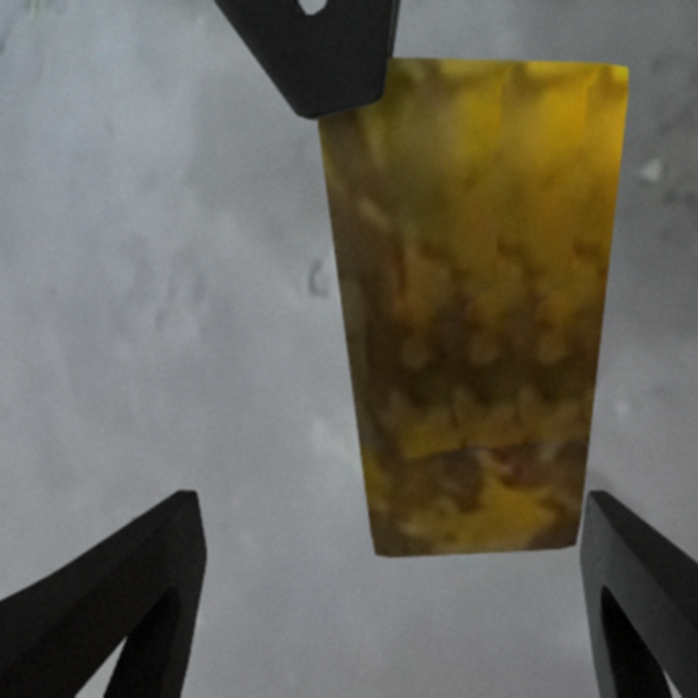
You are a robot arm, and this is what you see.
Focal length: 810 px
[request] how wide would u say the thin rectangular panel is
Use millimetres.
[reply] About 45 mm across.
[request] Estimate the physical length of the thin rectangular panel from the picture. Use millimetres.
[reply] Around 86 mm long.
[request] Camera-to-thin rectangular panel range (millimetres)?
[reply] Depth: 145 mm.
